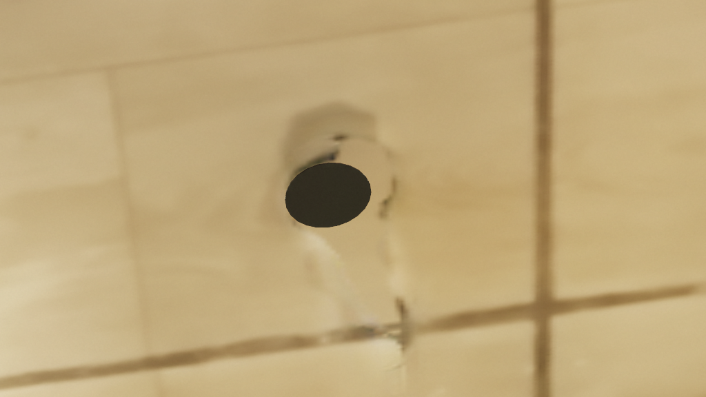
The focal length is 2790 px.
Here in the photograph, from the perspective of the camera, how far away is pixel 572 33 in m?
0.867

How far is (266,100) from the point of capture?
0.866 m

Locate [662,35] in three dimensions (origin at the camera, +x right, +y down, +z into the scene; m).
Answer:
(0.097, -0.051, 0.873)

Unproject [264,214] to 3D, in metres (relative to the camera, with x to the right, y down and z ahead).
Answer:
(-0.029, 0.005, 0.900)

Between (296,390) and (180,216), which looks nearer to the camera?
(180,216)

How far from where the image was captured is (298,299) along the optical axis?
929 mm

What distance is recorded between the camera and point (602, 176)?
911mm

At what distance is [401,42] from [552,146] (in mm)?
71

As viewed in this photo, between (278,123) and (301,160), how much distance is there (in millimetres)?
18

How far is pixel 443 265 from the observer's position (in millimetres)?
928

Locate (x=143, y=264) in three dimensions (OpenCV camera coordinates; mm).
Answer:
(-68, 21, 906)

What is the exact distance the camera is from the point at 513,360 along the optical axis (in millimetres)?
965

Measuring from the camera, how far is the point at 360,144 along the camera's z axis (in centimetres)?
88.5

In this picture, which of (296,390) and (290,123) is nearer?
(290,123)

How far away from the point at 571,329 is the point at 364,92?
13.8 centimetres

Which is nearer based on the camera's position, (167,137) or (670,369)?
(167,137)

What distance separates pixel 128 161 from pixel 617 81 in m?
0.156

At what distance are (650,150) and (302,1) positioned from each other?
0.447 feet

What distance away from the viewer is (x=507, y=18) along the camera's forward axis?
85.9cm

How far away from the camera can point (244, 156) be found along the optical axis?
881 mm

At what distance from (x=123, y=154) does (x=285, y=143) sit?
0.051 metres
